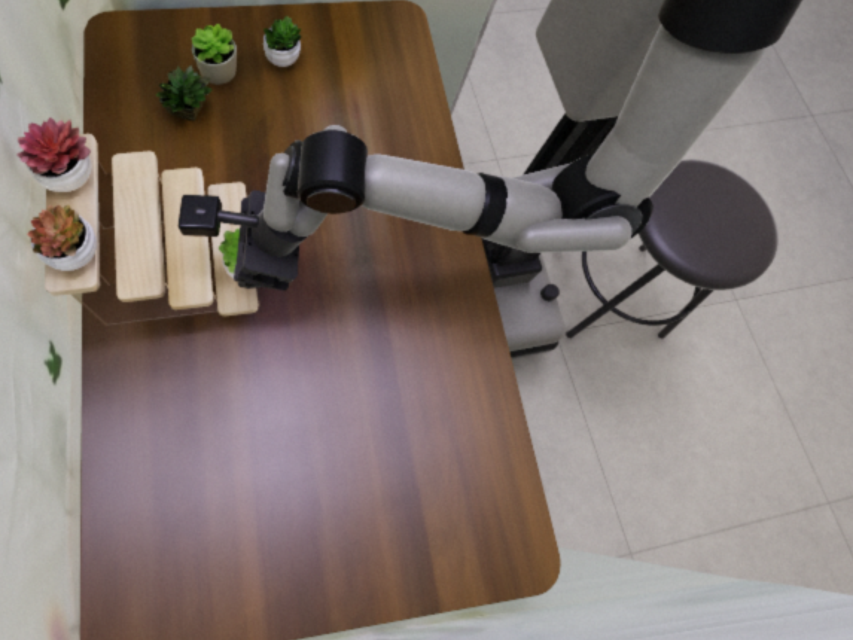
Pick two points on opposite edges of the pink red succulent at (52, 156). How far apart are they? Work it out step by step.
Physical span ≈ 6.6 cm
Edges: (31, 174), (78, 135)
Span in pixels = √((78 - 31)² + (174 - 135)²) = 61 px
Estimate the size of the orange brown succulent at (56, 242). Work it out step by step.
Physical span ≈ 5.9 cm
Edges: (40, 258), (84, 218)
Span in pixels = √((84 - 40)² + (258 - 218)²) = 59 px
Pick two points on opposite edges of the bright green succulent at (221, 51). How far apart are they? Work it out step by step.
Physical span ≈ 7.0 cm
Edges: (195, 60), (236, 47)
Span in pixels = √((236 - 195)² + (60 - 47)²) = 43 px
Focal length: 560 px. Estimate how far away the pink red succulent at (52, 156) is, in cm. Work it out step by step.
Depth = focal length · physical span / span in pixels = 560 · 6.6 / 61 = 60.6 cm
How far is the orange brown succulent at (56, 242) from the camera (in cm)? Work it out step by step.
Depth = focal length · physical span / span in pixels = 560 · 5.9 / 59 = 56.0 cm
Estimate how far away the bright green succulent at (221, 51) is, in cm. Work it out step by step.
Depth = focal length · physical span / span in pixels = 560 · 7.0 / 43 = 91.2 cm
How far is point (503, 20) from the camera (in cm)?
202.6
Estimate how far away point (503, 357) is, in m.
0.816
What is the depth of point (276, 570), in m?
0.698
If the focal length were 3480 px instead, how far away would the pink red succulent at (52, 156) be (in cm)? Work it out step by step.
Depth = focal length · physical span / span in pixels = 3480 · 6.6 / 61 = 376.5 cm
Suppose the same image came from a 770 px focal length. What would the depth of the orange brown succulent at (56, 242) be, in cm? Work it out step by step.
Depth = focal length · physical span / span in pixels = 770 · 5.9 / 59 = 77.0 cm
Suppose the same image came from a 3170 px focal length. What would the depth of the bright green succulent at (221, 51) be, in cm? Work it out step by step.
Depth = focal length · physical span / span in pixels = 3170 · 7.0 / 43 = 516.0 cm
